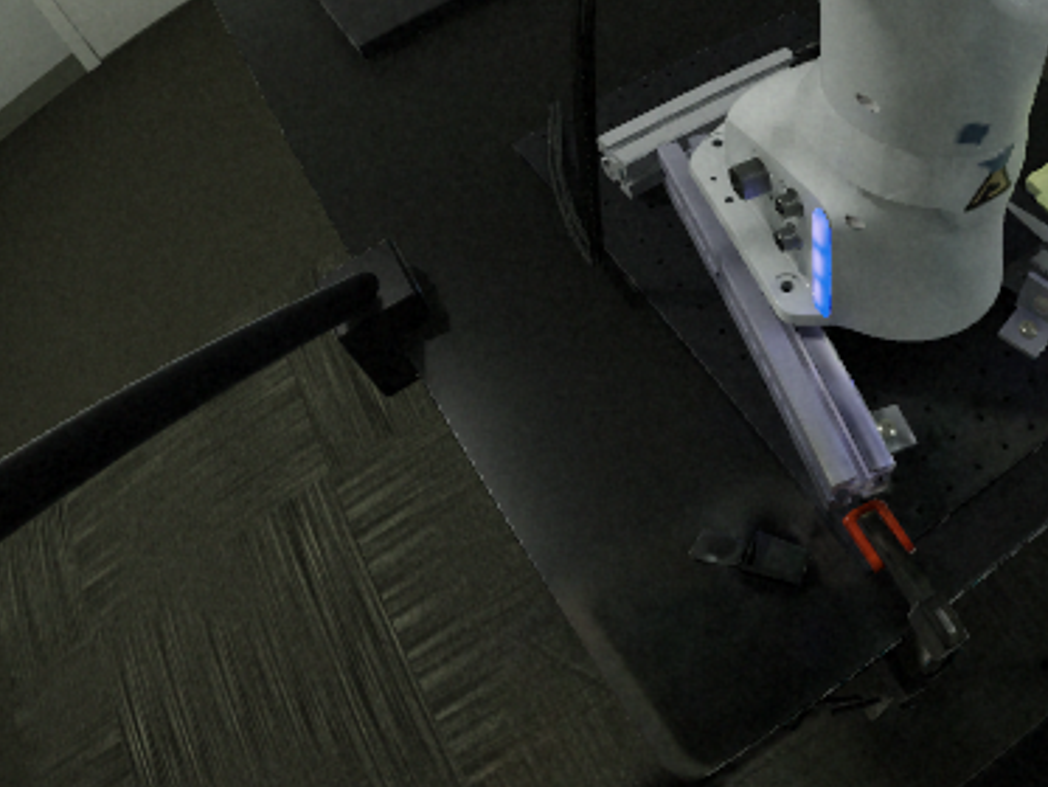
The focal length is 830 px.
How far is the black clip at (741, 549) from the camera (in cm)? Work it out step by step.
Physical size ≈ 6.9 cm
Opposite edges: (696, 537), (805, 568)
Apparent size = √((805 - 696)² + (568 - 537)²) = 113 px
Distance = focal length × physical size / apparent size = 830 × 6.9 / 113 = 50.7 cm
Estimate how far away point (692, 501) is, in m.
0.517
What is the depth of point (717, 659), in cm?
48.0
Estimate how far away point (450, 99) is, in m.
0.689
